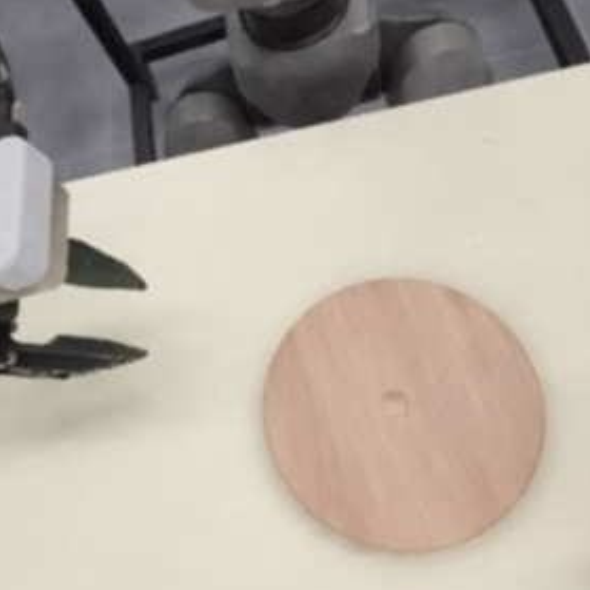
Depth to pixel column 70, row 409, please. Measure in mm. 327
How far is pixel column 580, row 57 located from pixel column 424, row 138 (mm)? 959
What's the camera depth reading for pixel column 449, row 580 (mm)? 262
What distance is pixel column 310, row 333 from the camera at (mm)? 302
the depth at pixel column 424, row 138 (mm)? 354
